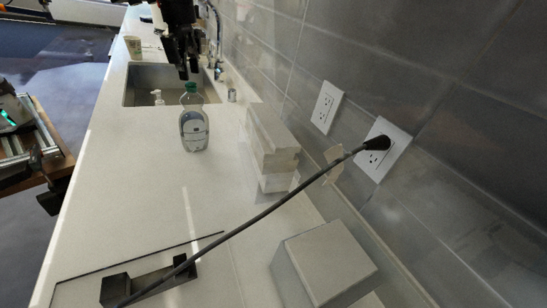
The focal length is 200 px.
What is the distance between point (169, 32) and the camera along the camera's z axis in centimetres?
43.5

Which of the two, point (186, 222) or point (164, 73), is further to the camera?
point (164, 73)

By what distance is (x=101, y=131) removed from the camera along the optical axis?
26.06 inches

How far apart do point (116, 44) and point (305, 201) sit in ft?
5.277

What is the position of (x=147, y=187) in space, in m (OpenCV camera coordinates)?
(-0.335, 0.088, 0.531)

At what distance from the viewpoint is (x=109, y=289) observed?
1.012ft

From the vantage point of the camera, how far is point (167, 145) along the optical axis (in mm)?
669

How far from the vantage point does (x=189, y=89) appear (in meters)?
0.538

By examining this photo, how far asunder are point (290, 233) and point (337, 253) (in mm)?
179

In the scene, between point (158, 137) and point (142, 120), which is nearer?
point (158, 137)

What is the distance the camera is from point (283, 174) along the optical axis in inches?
21.46

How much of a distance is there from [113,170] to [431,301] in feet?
2.534

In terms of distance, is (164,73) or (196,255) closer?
(196,255)

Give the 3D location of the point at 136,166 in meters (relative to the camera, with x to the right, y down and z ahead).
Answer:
(-0.397, 0.036, 0.577)

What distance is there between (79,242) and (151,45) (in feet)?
4.851

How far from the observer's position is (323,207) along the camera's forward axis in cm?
54.8

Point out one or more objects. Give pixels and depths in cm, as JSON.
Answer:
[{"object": "folded paper towel", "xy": [283, 140], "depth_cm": 50.0}, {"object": "clear holder", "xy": [258, 190], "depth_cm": 51.0}, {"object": "gray box", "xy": [329, 271], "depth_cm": 31.6}, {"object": "bottle", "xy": [194, 122], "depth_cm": 59.1}]

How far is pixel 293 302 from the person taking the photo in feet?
1.147
